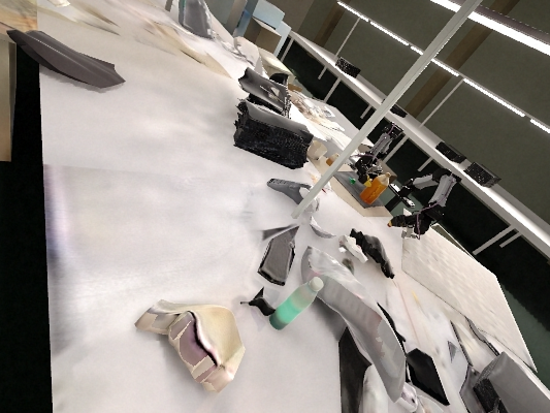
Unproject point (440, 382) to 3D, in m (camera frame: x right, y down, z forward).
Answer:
(0.554, 0.590, 1.007)

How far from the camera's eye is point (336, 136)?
3.019 metres

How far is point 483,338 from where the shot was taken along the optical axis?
137.2 centimetres

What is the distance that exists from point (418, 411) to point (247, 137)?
4.124 ft

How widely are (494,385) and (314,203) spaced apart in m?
0.895

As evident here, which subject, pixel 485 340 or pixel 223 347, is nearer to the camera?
pixel 223 347

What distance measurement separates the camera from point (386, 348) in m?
0.706

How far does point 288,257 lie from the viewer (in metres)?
1.073

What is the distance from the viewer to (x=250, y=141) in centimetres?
149.6

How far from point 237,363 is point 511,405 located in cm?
99.9

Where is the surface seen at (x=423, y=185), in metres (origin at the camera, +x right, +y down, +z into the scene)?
(0.898, -0.133, 1.806)

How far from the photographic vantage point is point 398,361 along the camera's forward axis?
70.2 centimetres

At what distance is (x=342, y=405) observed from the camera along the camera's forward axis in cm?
77.4

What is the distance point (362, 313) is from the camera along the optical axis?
76.8 cm

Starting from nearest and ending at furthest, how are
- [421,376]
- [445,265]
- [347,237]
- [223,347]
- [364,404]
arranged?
[223,347], [364,404], [421,376], [347,237], [445,265]

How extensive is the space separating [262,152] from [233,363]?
112.3 centimetres

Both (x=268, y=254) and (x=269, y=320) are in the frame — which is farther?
(x=268, y=254)
